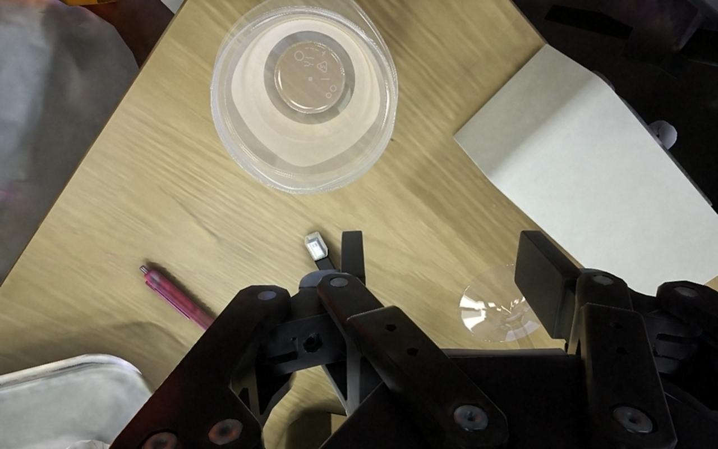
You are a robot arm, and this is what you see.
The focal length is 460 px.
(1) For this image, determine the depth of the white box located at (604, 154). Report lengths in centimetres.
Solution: 25.1 cm
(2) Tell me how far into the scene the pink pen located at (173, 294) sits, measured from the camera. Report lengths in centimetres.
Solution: 33.9 cm
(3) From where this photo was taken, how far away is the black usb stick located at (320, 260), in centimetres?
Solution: 32.9 cm
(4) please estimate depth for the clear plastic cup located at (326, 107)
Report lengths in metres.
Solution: 0.286 m
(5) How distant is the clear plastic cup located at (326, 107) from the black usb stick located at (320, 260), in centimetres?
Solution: 10.8 cm
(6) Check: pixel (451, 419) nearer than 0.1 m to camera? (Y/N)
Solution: Y
